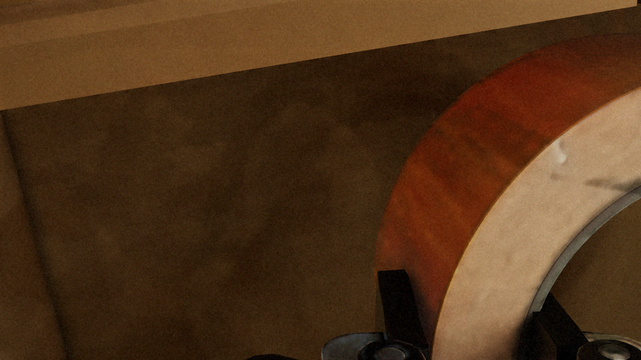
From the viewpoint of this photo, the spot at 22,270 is 24.5 cm away.
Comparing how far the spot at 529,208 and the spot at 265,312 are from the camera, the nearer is the spot at 529,208.
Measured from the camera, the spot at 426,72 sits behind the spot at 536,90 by 10.2 cm.
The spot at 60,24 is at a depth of 12.5 cm.
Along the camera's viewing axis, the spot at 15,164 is 25.5 cm out.
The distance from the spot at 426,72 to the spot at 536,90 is 10.5 cm.
